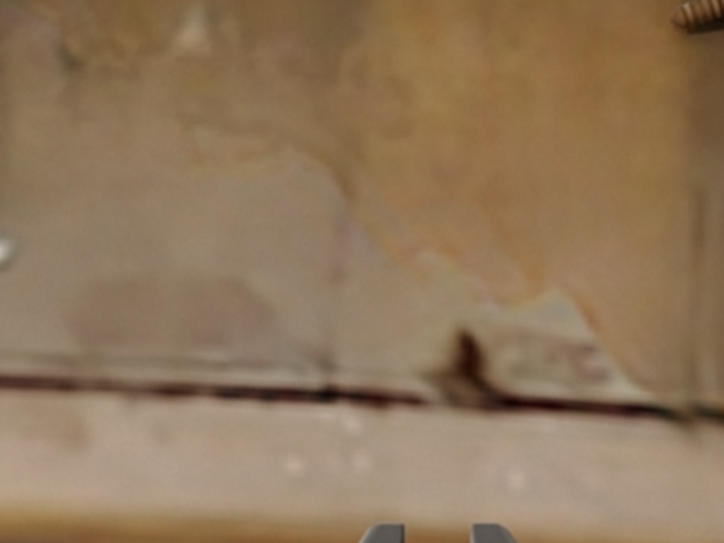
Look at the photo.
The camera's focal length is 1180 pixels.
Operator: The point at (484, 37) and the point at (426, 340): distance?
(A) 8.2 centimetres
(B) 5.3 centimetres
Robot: (B)
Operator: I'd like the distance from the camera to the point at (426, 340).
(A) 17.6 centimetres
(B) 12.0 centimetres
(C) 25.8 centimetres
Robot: (A)
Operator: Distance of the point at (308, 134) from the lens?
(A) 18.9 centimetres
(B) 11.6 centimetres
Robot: (A)
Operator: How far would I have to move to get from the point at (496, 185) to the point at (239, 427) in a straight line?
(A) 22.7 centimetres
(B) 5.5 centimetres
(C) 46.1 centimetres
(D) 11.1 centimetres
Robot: (B)
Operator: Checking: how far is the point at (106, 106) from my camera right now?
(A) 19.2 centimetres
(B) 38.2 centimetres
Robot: (A)
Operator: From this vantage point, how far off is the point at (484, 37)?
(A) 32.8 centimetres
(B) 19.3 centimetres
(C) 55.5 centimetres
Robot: (B)
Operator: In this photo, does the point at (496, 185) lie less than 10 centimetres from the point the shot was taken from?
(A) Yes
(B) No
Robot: (B)
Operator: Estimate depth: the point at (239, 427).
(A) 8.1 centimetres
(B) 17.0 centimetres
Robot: (B)
